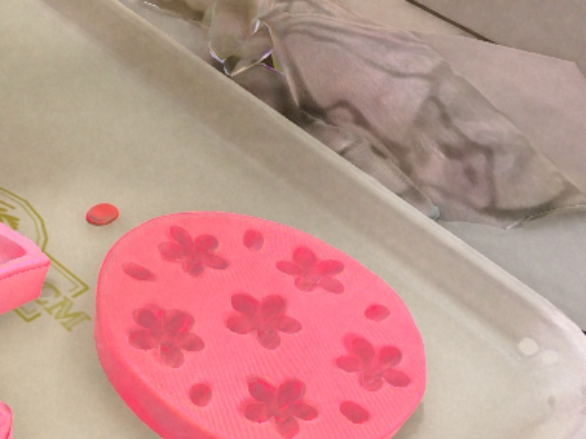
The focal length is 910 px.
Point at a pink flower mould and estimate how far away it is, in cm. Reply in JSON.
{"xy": [292, 333], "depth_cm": 28.8}
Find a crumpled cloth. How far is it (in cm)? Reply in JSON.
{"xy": [503, 164], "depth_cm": 39.1}
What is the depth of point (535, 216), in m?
0.392
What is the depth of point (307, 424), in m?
0.257
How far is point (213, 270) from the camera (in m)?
0.295
